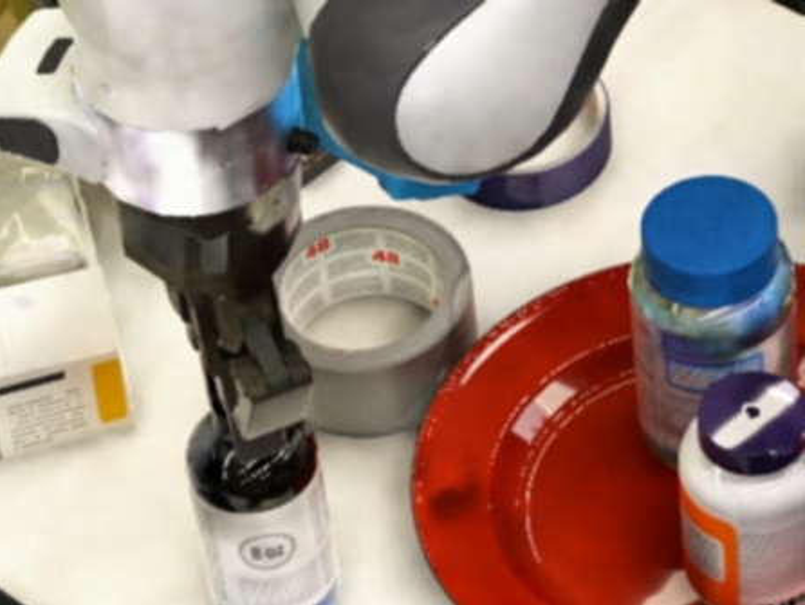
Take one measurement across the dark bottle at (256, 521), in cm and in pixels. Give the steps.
True size ≈ 5.8 cm
Endpoints: (198, 531), (328, 510)
Size in pixels = √((328 − 198)² + (531 − 510)²) = 132 px
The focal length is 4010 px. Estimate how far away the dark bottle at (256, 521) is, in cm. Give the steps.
Depth = focal length × true size ÷ size in pixels = 4010 × 5.8 ÷ 132 = 176.2 cm
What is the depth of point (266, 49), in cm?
152.3
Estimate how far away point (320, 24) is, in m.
1.452
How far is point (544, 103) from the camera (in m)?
1.439
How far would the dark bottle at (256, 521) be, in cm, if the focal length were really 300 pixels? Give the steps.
Depth = focal length × true size ÷ size in pixels = 300 × 5.8 ÷ 132 = 13.2 cm
